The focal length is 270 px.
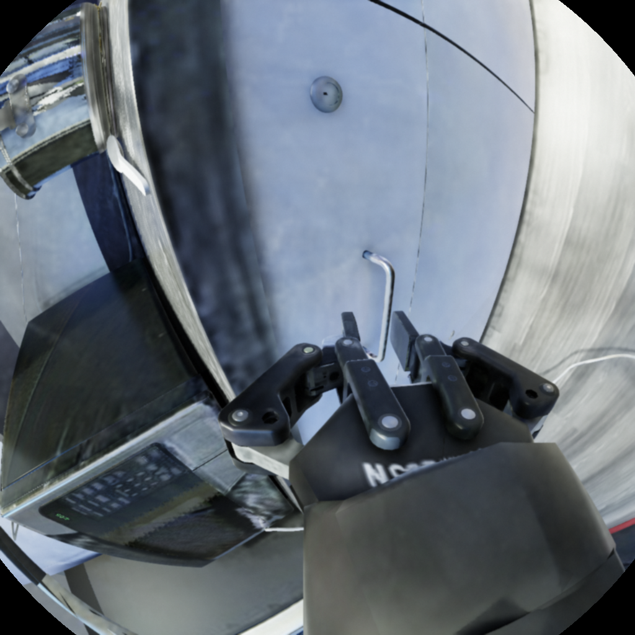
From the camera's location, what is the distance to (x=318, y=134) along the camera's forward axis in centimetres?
12.7

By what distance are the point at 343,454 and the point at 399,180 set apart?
0.19 meters

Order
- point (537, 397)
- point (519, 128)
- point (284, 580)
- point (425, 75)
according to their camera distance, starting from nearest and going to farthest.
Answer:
1. point (537, 397)
2. point (425, 75)
3. point (519, 128)
4. point (284, 580)

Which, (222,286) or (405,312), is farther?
(405,312)

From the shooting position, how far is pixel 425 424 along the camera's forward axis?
79 millimetres

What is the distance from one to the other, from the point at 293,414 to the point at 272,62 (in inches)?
6.42

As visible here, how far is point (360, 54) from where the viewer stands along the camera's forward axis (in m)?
0.11

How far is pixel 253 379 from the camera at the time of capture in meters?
0.17

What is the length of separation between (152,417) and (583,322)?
104.7 centimetres

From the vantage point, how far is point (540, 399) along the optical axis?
0.253ft

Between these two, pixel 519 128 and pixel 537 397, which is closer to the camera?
pixel 537 397

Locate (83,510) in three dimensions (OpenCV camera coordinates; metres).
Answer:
(-0.269, 0.222, 0.176)

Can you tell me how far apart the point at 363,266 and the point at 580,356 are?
94.1 centimetres

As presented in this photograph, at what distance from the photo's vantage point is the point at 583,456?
652mm

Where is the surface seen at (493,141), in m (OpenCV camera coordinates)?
(0.246, -0.246, 0.273)

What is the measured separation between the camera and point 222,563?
1.859ft

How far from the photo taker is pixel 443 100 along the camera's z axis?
0.565 ft
